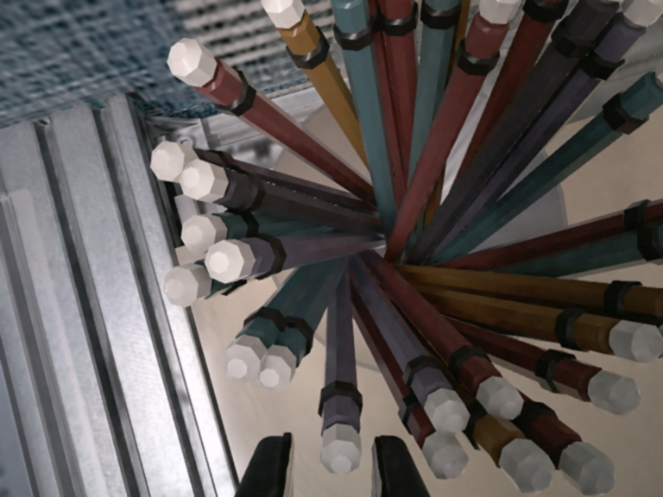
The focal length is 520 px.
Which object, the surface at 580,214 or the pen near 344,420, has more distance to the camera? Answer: surface at 580,214
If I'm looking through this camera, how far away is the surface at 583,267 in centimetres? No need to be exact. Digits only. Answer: 12
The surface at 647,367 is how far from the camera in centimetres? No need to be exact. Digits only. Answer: 25
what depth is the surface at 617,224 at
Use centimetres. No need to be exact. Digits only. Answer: 11
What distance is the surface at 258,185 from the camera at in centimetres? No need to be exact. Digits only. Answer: 10
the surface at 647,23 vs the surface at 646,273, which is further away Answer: surface at 646,273
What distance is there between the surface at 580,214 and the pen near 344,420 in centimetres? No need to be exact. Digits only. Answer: 22
